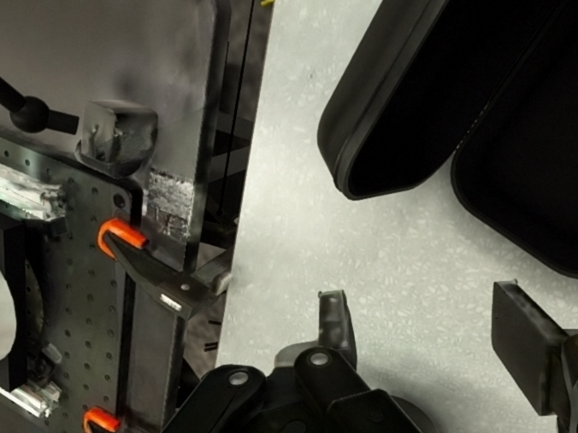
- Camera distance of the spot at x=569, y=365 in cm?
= 11.1
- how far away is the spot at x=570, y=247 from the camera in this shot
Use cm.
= 28.3
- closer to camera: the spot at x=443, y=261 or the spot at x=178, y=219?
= spot at x=443, y=261
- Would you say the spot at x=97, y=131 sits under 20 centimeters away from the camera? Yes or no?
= no
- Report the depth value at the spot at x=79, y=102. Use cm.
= 42.8
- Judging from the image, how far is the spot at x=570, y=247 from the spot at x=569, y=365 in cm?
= 19.7
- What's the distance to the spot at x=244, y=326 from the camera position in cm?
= 42.5
